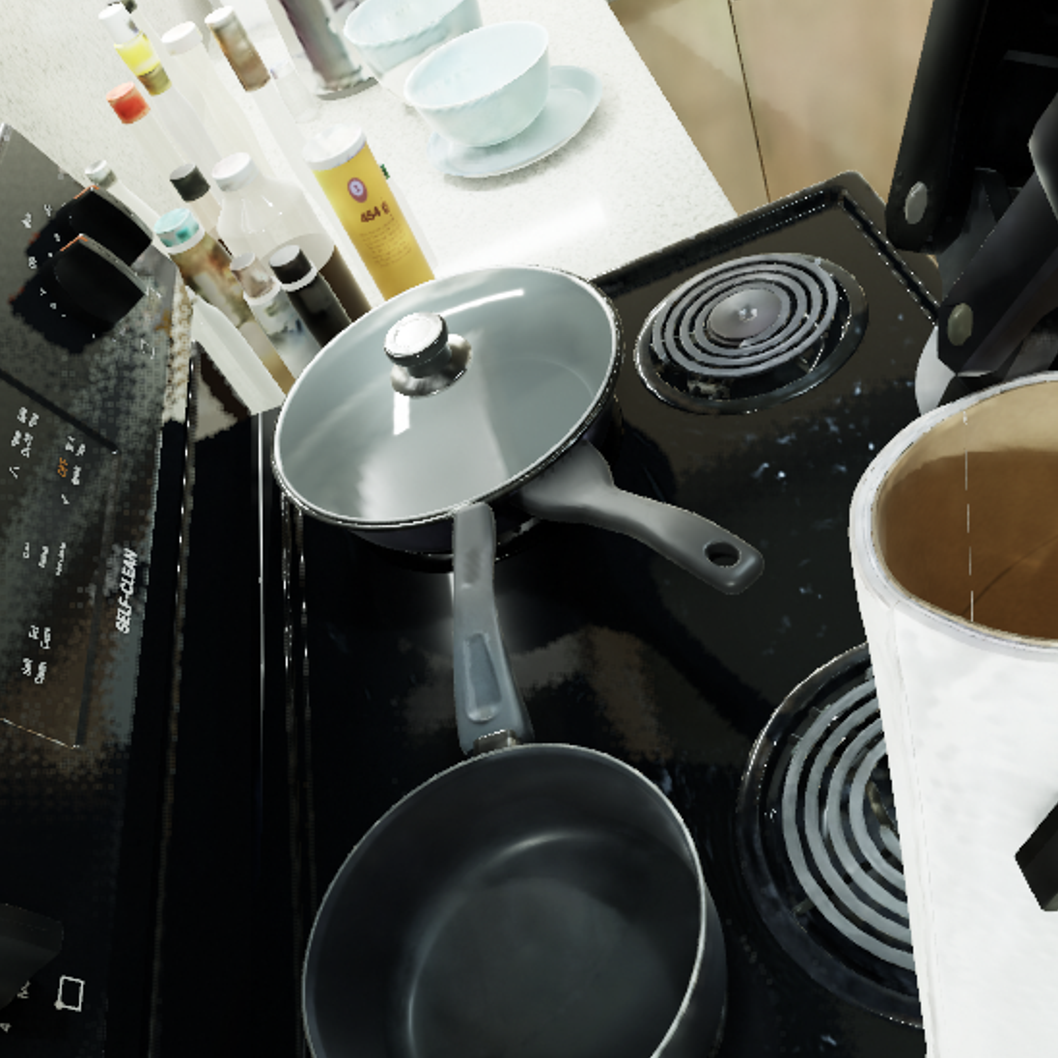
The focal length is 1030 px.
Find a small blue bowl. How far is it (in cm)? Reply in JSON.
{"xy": [452, 95], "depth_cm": 126.7}
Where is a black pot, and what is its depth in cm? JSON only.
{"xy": [564, 1030], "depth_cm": 51.3}
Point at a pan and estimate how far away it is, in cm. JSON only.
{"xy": [576, 501], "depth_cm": 65.4}
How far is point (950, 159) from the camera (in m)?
0.128
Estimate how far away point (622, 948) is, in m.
0.529
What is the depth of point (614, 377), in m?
0.705
